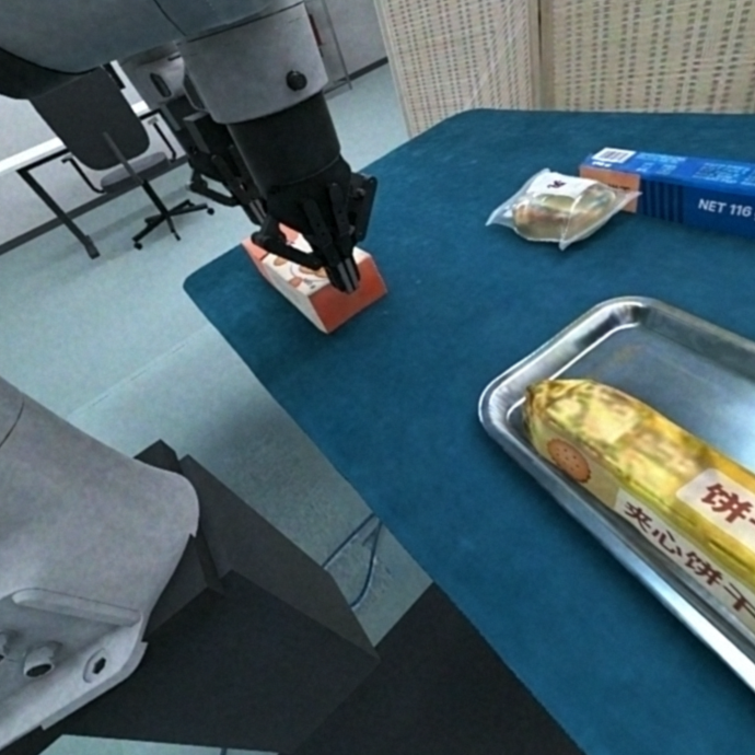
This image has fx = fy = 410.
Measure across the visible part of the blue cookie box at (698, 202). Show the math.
Real size ≈ 7.2 cm
Edges: (696, 227), (703, 158)
Size in the image = √((703 - 696)² + (227 - 158)²) = 69 px
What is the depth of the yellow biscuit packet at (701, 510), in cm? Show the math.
Real size ≈ 6.2 cm
Edges: (664, 553), (741, 465)
Size in the image = √((741 - 664)² + (553 - 465)²) = 117 px
Depth = focal length × real size / size in the image = 410 × 6.2 / 117 = 21.7 cm
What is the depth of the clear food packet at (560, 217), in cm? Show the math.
Real size ≈ 7.7 cm
Edges: (554, 241), (573, 176)
Size in the image = √((573 - 554)² + (241 - 176)²) = 68 px
Depth = focal length × real size / size in the image = 410 × 7.7 / 68 = 46.4 cm
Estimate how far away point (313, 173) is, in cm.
30.9
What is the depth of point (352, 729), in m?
0.69
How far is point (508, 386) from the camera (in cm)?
32.7
